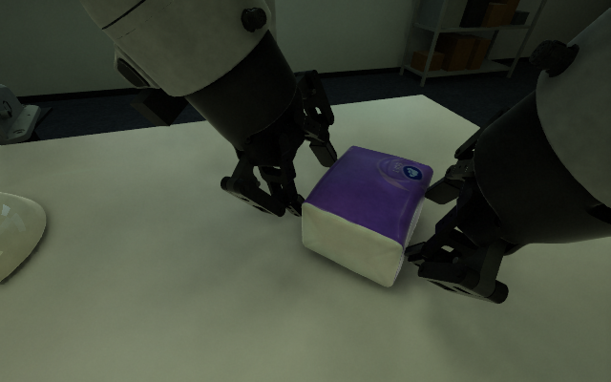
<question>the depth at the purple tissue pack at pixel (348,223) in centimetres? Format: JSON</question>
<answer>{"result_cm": 22.9}</answer>
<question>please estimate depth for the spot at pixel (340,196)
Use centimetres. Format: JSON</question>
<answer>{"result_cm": 24.9}</answer>
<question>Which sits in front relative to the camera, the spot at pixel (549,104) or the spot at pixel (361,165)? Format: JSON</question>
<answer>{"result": "spot at pixel (549,104)"}</answer>
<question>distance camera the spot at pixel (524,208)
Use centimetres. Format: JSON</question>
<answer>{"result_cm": 12.7}</answer>
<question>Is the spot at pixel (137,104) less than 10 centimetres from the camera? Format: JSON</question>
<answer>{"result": false}</answer>
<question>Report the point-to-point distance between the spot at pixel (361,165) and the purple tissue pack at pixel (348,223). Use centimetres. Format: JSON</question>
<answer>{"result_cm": 8.1}</answer>
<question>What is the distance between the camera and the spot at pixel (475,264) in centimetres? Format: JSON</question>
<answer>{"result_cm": 15.9}</answer>
